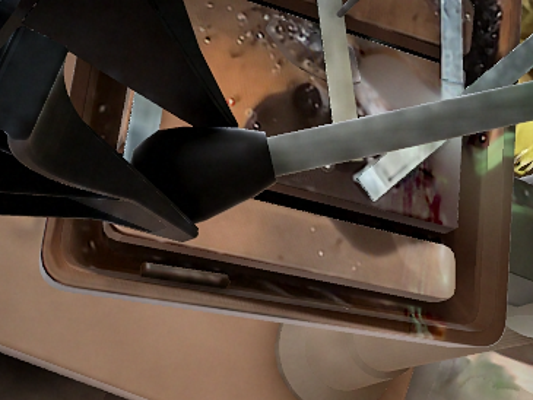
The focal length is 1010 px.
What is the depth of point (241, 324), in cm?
145.2
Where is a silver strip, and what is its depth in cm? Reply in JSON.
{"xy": [450, 35], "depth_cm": 78.8}
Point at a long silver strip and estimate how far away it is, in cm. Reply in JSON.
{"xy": [494, 78], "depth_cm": 80.0}
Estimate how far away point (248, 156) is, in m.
0.31
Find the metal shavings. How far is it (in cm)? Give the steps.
Position in the image: (307, 50)
Opposite edges: (265, 29), (324, 58)
Size in pixels = √((324 - 265)² + (58 - 29)²) = 66 px
Physical size ≈ 4.6 cm
Distance = focal length · physical size / size in pixels = 1010 · 4.6 / 66 = 70.4 cm
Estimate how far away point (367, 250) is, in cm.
72.6
